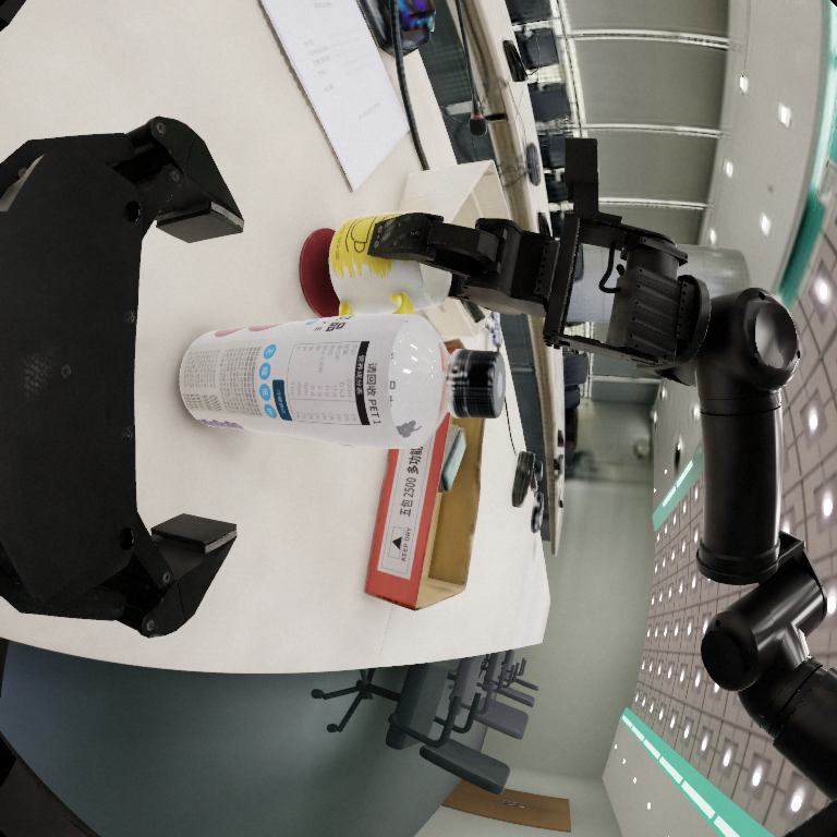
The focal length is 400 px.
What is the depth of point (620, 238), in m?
0.257
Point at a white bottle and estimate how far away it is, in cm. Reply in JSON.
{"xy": [368, 386], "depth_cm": 16.5}
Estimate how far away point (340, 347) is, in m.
0.173
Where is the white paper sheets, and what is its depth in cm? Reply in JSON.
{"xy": [348, 97], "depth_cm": 34.5}
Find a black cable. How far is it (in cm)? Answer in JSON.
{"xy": [397, 32], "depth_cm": 36.0}
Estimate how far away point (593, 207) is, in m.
0.255
